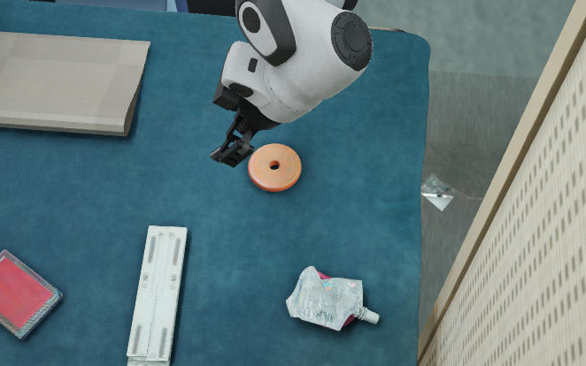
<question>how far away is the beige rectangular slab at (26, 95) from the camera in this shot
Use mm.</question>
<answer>1304 mm</answer>
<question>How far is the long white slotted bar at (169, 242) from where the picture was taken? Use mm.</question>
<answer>1179 mm</answer>
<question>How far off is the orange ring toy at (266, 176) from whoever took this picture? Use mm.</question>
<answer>1236 mm</answer>
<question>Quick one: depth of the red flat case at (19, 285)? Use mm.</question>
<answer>1156 mm</answer>
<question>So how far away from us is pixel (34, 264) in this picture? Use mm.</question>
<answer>1184 mm</answer>
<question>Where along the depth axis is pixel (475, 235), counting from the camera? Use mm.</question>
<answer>887 mm</answer>
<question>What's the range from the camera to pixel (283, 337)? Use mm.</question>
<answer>1120 mm</answer>
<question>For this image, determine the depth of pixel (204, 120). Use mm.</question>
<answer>1309 mm</answer>
